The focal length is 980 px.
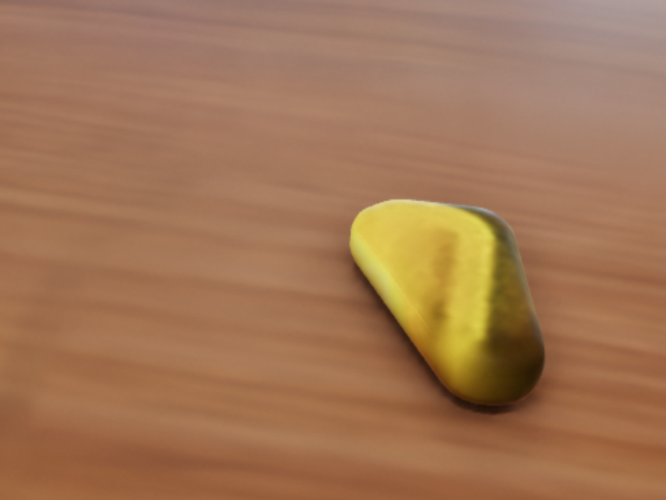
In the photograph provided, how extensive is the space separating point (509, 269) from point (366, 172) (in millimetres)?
43

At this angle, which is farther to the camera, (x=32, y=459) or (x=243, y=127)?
(x=243, y=127)

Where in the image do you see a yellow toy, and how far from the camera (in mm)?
(471, 324), 136 mm

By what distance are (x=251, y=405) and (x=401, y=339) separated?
26mm

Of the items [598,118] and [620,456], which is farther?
[598,118]

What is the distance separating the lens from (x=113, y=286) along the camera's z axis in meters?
0.153

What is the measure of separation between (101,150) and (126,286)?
1.45 inches

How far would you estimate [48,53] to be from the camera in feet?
0.670

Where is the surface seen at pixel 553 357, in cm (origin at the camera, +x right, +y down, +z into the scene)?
(3.3, 1.6, 14.7)

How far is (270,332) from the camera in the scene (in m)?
0.147

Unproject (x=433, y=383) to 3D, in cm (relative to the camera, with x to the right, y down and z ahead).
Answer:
(1.5, 1.9, 14.2)

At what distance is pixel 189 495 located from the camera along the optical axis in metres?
0.124

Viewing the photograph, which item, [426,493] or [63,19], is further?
[63,19]

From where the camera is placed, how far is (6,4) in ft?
0.717

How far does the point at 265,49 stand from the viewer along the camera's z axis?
0.212 metres

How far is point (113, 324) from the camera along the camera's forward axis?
14.6 centimetres

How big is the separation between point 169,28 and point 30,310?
0.296ft

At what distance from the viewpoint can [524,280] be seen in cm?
14.6
